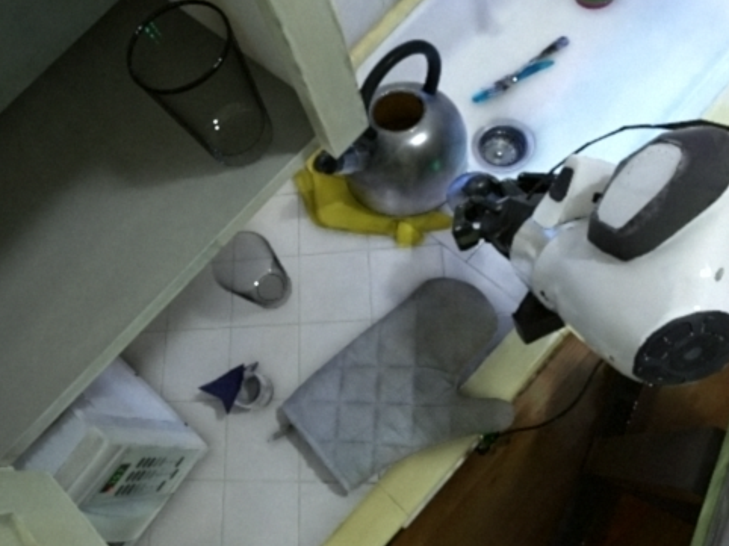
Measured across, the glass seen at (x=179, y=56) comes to 7.3 cm.
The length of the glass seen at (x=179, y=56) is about 14.2 cm.
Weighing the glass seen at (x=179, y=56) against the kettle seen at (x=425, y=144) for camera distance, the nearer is the glass.
